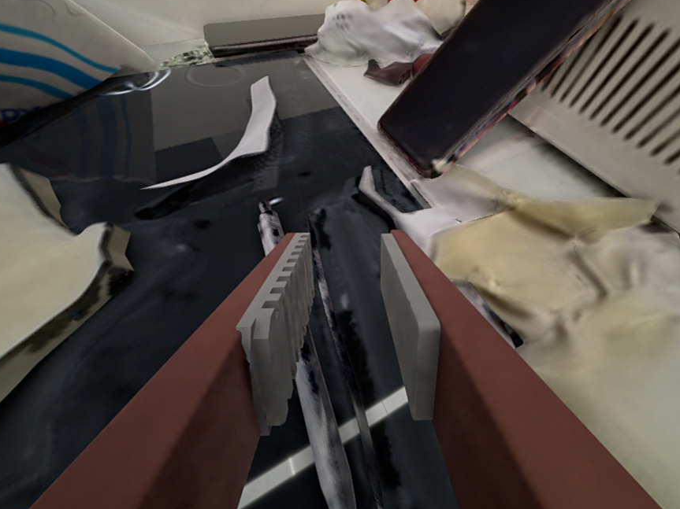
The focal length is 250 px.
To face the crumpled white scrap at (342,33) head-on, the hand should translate 0.4 cm left and 15.3 cm up.
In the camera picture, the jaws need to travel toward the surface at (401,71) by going up.
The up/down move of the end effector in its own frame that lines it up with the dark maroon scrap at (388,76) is 10.7 cm up.
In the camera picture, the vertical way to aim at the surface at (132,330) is down.
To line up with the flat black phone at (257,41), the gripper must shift left.
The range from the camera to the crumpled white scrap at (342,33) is 26.8 cm.
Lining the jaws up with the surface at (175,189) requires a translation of 10.9 cm left and 0.9 cm up.
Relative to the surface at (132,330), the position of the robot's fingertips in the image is higher.
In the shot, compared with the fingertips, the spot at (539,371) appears lower.
